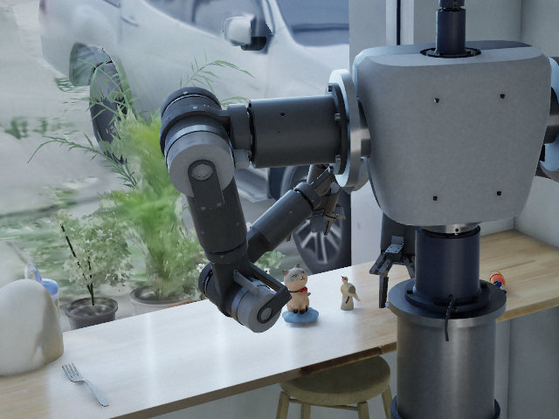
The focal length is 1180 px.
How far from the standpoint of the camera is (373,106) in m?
1.70

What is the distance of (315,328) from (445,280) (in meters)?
0.59

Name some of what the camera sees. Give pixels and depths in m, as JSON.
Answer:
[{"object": "cat figurine", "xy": [297, 287], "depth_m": 2.358}, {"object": "metal fork", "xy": [103, 401], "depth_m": 2.080}]

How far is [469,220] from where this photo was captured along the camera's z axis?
68.83 inches

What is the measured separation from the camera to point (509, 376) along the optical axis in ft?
9.96

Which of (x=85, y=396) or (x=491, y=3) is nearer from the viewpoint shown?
(x=85, y=396)

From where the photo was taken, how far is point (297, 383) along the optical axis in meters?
2.41

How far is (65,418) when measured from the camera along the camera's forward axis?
2033 mm

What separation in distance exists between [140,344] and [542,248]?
1016 millimetres

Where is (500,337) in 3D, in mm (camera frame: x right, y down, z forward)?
(561, 324, 2993)

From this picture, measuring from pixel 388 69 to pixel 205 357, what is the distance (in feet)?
2.64

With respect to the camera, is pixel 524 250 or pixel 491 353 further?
pixel 524 250

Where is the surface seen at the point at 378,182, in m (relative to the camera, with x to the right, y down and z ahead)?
(0.148, -0.040, 1.762)

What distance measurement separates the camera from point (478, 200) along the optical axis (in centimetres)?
174.0

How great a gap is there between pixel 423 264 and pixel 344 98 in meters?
0.31

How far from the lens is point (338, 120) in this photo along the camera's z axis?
1706 mm

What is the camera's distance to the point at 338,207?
239.9cm

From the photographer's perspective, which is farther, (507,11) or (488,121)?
(507,11)
